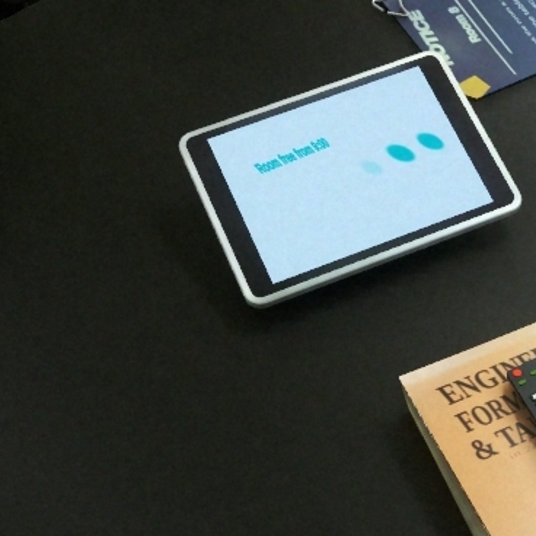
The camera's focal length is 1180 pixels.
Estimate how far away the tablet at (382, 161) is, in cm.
107.8
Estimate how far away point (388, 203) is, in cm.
104.3
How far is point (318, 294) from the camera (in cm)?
104.5
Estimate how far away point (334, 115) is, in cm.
107.7
